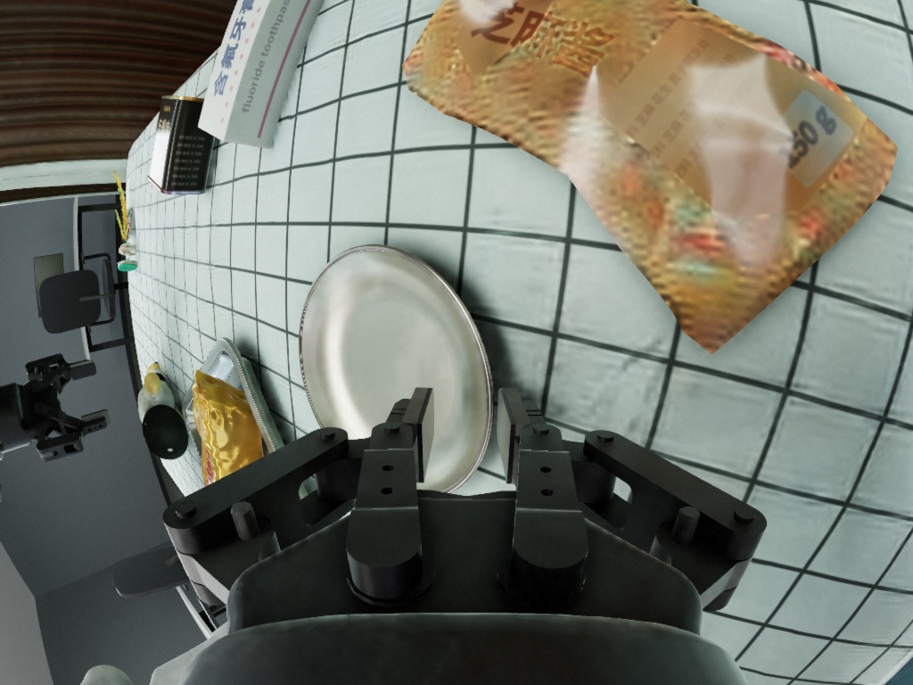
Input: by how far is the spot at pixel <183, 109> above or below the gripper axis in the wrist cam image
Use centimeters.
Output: Up: 20.0 cm.
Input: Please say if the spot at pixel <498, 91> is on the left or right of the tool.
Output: Right.
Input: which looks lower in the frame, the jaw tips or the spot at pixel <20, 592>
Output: The spot at pixel <20, 592>.
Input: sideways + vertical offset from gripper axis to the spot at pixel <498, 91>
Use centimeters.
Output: Right: 1.2 cm and up: 12.6 cm.
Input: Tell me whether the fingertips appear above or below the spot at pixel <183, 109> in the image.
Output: Below.
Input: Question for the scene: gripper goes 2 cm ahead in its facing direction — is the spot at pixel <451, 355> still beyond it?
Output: Yes.
